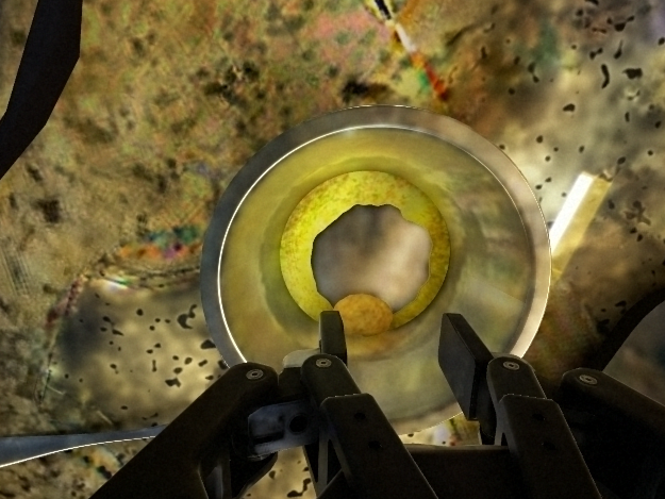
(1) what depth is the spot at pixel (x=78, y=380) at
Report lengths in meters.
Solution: The camera sees the spot at pixel (x=78, y=380) at a depth of 0.235 meters.
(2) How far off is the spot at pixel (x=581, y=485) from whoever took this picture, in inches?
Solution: The spot at pixel (x=581, y=485) appears at a camera distance of 2.9 inches.
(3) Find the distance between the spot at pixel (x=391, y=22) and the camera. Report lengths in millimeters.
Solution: The z-distance from the camera to the spot at pixel (x=391, y=22) is 193 millimeters.
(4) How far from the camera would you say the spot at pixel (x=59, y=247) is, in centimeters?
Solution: The spot at pixel (x=59, y=247) has a depth from the camera of 21.5 centimeters.
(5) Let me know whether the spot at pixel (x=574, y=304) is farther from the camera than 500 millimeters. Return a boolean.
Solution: False
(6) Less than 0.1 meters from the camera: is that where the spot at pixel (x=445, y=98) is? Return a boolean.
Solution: False
